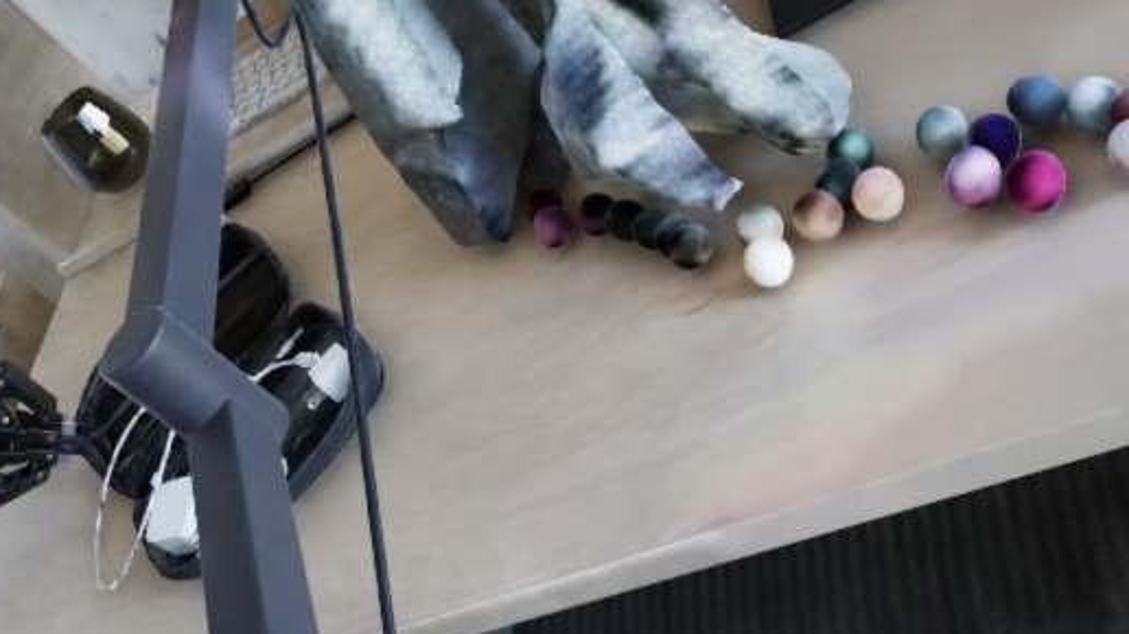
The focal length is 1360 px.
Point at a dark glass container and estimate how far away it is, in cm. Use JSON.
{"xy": [97, 154], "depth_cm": 137.8}
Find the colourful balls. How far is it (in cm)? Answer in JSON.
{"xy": [1042, 189], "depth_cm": 64.7}
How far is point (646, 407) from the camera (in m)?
0.76
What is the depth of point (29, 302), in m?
1.71
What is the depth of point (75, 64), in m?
1.56
